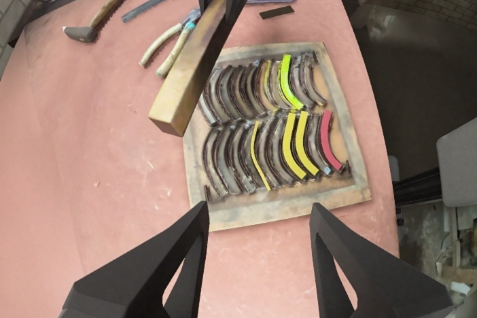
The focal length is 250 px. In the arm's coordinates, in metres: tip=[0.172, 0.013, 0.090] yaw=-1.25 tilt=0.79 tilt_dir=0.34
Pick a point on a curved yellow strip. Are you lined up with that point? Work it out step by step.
Curved yellow strip: at (293, 163)
Going straight down, the gripper lands at: (260, 217)
Error right in the image ≈ 0.038 m
Error up in the image ≈ 0.064 m
Image right, in the arm's axes = (cos(yaw), sin(yaw)) = (cos(-1.25), sin(-1.25)) = (0.315, -0.949)
Image up, in the arm's axes = (-sin(yaw), cos(yaw)) = (0.949, 0.315)
Move = error right × image right + error up × image up = 0.038 × (0.315, -0.949) + 0.064 × (0.949, 0.315) = (0.073, -0.016) m
Target = tip + move = (0.172, 0.013) + (0.073, -0.016) = (0.245, -0.003) m
Distance to move = √(0.073² + (-0.016)²) = 0.075 m
Lined up (within 0.02 m)? 0.075 ≥ 0.02, so no
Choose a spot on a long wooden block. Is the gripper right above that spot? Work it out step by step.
Long wooden block: at (211, 28)
Going straight down, the gripper lands at: (260, 217)
Error right in the image ≈ -0.052 m
Error up in the image ≈ 0.180 m
Image right, in the arm's axes = (cos(yaw), sin(yaw)) = (cos(-1.25), sin(-1.25)) = (0.315, -0.949)
Image up, in the arm's axes = (-sin(yaw), cos(yaw)) = (0.949, 0.315)
Move = error right × image right + error up × image up = -0.052 × (0.315, -0.949) + 0.180 × (0.949, 0.315) = (0.154, 0.106) m
Target = tip + move = (0.172, 0.013) + (0.154, 0.106) = (0.326, 0.119) m
Distance to move = √(0.154² + 0.106²) = 0.187 m
Lined up (within 0.02 m)? 0.187 ≥ 0.02, so no
